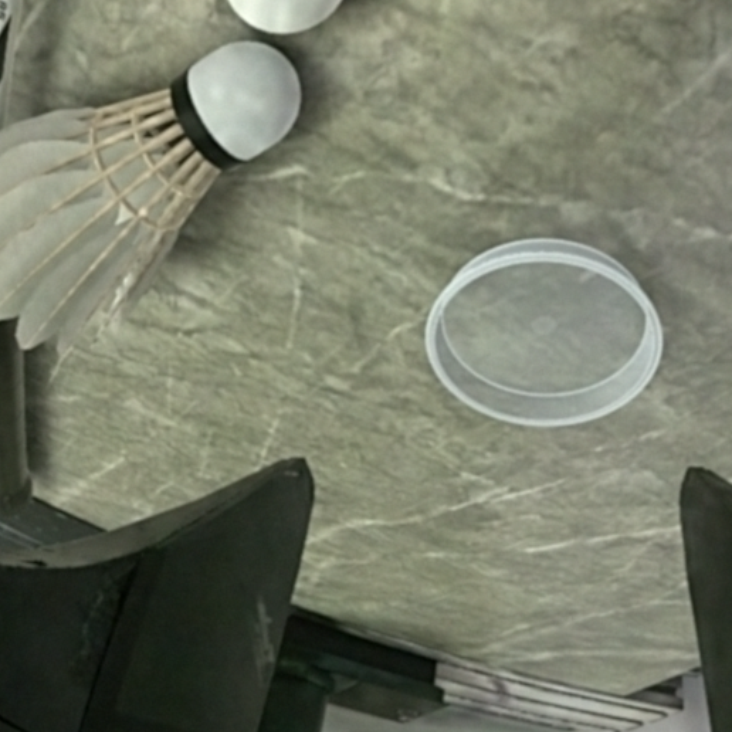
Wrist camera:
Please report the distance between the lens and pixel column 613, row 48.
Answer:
13.6 cm
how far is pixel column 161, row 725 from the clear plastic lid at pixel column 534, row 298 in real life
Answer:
14.5 cm
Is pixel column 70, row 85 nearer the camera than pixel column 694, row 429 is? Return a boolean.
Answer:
True
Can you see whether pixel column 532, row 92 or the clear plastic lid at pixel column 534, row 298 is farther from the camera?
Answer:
The clear plastic lid at pixel column 534, row 298
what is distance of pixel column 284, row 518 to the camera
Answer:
14.3 cm
